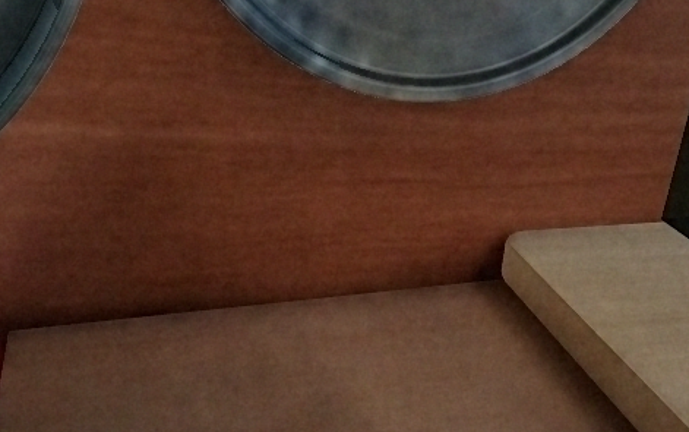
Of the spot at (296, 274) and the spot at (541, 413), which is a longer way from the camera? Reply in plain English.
Between the spot at (296, 274) and the spot at (541, 413), the more distant from the lens is the spot at (296, 274).

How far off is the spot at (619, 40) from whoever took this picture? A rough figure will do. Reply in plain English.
The spot at (619, 40) is at a depth of 16 cm.

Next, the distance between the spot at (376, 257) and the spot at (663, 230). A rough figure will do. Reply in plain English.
Measured point to point, the spot at (376, 257) and the spot at (663, 230) are 6 cm apart.

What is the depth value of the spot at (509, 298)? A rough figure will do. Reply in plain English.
The distance from the camera to the spot at (509, 298) comes out to 17 cm.

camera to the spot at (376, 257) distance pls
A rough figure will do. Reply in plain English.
The z-distance from the camera to the spot at (376, 257) is 17 cm.

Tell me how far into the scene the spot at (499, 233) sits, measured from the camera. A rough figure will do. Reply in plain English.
Along the camera's viewing axis, the spot at (499, 233) is 17 cm out.

